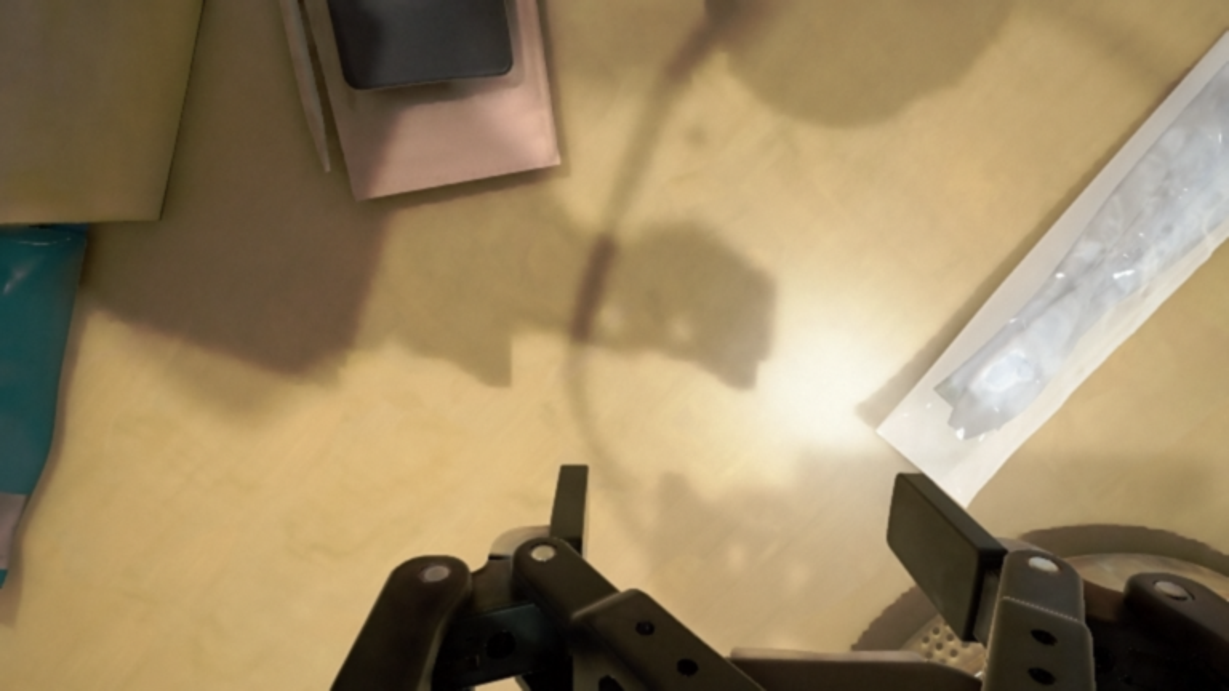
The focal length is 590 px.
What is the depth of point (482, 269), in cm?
20.6
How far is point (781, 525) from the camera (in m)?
0.230
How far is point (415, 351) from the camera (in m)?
0.212
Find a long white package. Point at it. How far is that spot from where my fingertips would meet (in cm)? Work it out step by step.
Where the fingertips would meet: pixel (730, 485), depth ≈ 16.7 cm
Long white package: pixel (1093, 288), depth ≈ 19.2 cm
Ahead = object depth - fingertip depth = 19.2 - 16.7 = 2.5 cm
Right of the fingertips ≈ 12.3 cm
Down from the fingertips ≈ -5.8 cm
Distance = √(ahead² + right² + down²) = √(2.5² + 12.3² + (-5.8)²) = 13.8 cm
